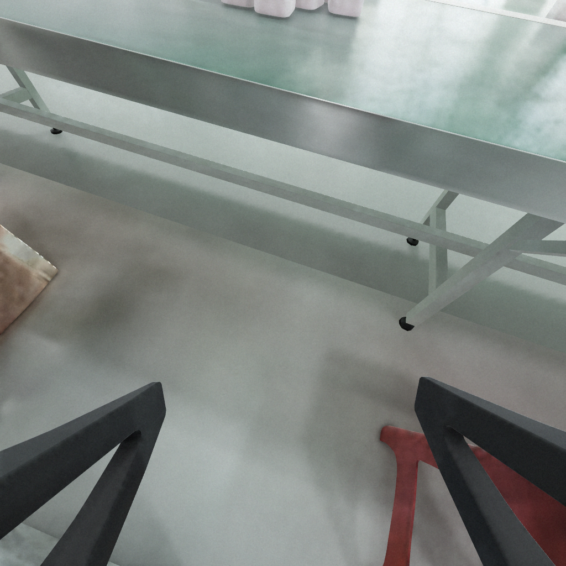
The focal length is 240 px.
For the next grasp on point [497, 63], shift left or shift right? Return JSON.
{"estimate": "right"}

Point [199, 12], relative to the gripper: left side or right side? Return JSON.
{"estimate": "left"}

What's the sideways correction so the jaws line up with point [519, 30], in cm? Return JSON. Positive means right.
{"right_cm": 24.5}

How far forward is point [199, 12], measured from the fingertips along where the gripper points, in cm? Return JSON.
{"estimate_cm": 16.2}

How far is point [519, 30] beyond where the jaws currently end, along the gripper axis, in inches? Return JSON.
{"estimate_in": 9.8}

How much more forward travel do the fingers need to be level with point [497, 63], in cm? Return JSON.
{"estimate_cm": 14.7}

